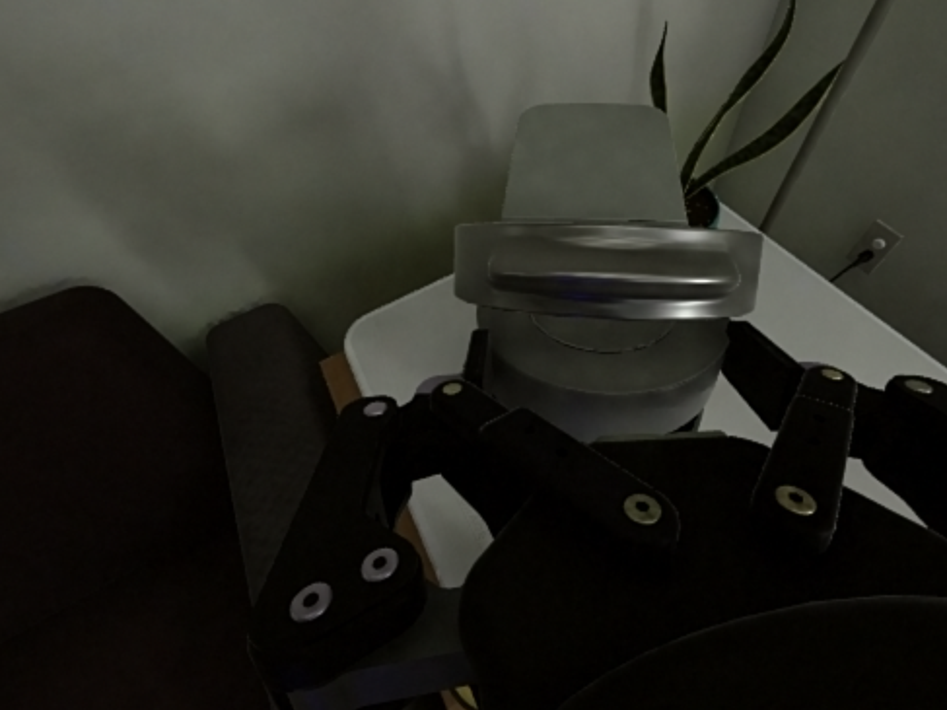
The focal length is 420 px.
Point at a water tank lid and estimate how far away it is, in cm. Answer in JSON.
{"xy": [590, 139], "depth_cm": 29.6}
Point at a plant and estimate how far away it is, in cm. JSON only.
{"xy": [699, 216], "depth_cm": 53.9}
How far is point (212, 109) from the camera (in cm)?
50.2
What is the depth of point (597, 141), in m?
0.29
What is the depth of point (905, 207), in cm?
83.1
